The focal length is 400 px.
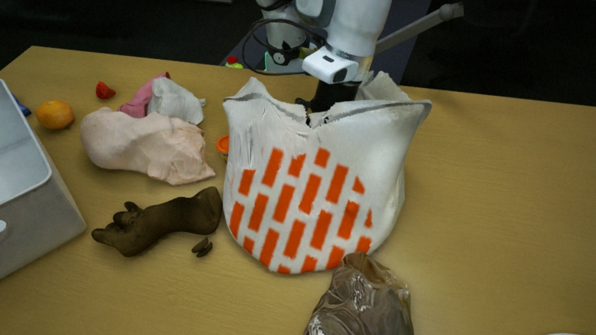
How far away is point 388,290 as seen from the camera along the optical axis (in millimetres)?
554

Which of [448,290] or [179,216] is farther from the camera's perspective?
[179,216]

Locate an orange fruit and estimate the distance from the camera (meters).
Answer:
(48, 115), 0.917 meters

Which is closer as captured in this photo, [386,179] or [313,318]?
[313,318]

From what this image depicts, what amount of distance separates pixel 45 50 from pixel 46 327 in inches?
36.10

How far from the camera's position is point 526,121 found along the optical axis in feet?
3.001

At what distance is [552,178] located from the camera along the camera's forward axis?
79.7 cm

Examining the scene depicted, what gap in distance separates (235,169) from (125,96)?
1.702 feet

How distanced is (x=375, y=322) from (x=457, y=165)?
0.436 metres

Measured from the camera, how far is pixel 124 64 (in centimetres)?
114.3

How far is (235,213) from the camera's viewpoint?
698mm

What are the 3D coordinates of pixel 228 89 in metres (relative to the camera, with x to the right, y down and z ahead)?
(-0.183, -0.205, 1.041)

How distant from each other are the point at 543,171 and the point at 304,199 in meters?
0.514

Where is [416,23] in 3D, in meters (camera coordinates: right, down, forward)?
(0.274, -0.334, 0.915)

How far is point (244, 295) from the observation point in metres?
0.657

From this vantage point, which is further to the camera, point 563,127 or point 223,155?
point 563,127

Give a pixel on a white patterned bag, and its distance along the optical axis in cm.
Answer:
[308, 207], 67.1 cm

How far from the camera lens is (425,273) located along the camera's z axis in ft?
2.199

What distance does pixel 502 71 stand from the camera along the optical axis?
91.45 inches
